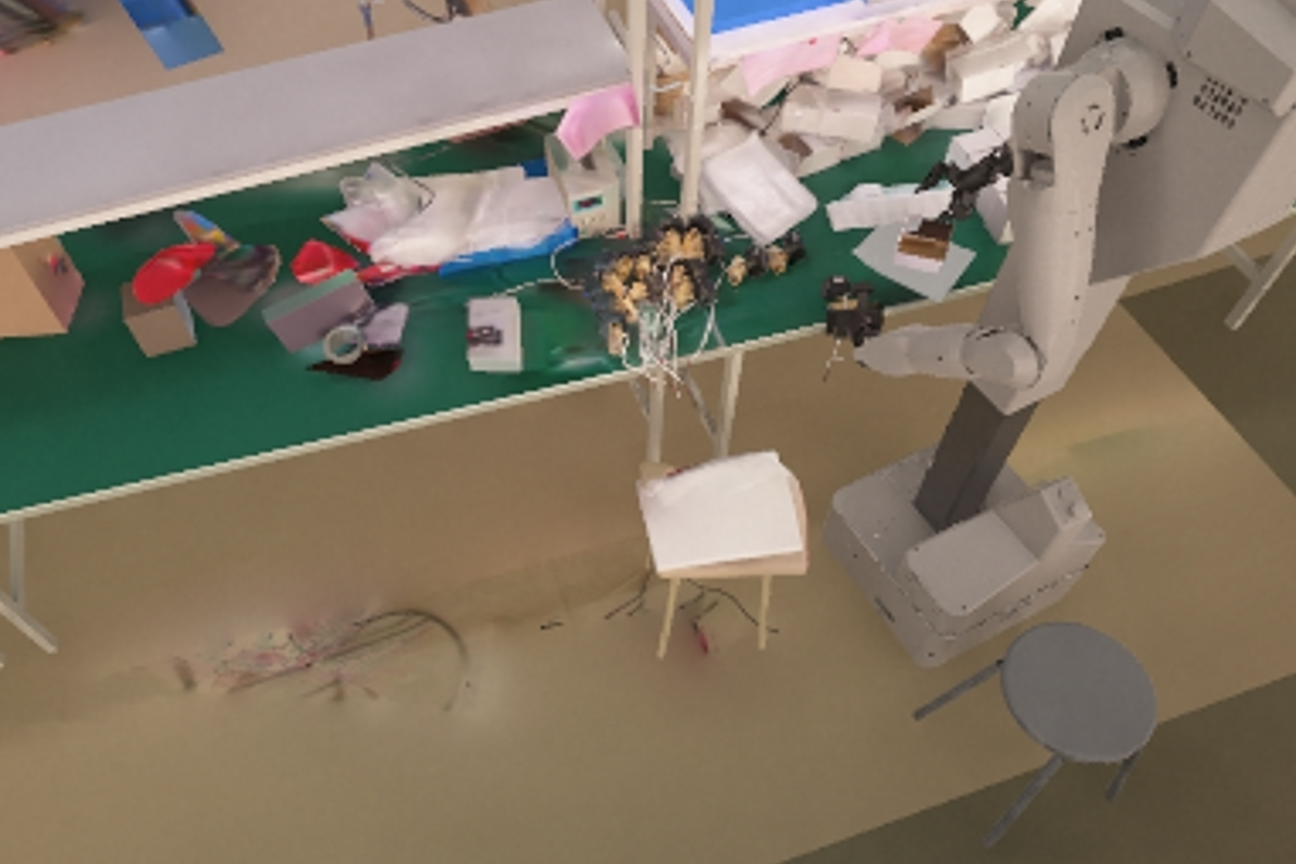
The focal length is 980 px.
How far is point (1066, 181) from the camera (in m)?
1.50
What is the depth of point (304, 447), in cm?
221.5
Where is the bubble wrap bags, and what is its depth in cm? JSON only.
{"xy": [739, 171], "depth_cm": 250.1}
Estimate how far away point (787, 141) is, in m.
2.64
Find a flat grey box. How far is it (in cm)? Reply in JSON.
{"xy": [348, 297], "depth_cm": 234.1}
